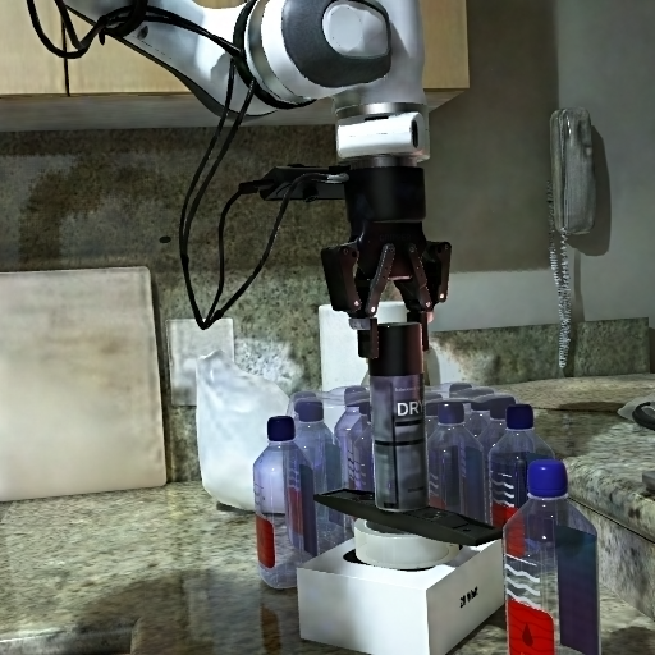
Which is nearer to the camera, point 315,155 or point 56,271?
point 56,271

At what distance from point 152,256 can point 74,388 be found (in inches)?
9.73

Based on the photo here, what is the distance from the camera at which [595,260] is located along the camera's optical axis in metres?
1.655

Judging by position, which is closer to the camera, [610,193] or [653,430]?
[653,430]

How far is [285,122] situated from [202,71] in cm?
69.2

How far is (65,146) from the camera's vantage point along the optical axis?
143.4 cm

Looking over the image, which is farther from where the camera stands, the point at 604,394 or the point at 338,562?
the point at 604,394

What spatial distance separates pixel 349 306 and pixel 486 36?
0.983m

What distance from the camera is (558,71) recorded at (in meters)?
1.622

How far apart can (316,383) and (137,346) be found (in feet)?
1.012

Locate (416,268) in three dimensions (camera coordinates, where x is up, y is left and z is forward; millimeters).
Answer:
(55, -83, 830)

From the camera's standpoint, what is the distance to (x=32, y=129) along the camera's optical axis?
1413 mm

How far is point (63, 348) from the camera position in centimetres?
142.5

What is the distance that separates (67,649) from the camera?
885 millimetres

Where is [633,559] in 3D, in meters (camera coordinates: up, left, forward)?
(-0.223, -0.294, 0.858)

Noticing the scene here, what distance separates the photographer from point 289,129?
1.501 metres

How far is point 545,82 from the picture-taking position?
1.618 m
